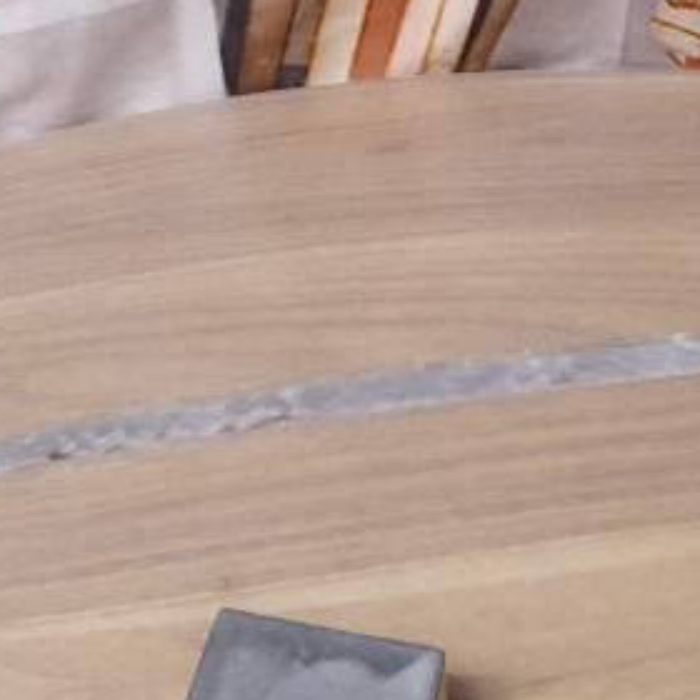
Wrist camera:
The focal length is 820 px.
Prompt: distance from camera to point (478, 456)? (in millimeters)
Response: 273

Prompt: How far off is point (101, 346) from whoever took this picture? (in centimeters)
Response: 33.4

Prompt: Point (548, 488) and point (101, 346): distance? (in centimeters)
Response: 19.0

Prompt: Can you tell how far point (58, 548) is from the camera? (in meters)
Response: 0.262

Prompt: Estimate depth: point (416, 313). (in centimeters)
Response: 32.8

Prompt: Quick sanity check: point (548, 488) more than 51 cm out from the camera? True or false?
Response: false

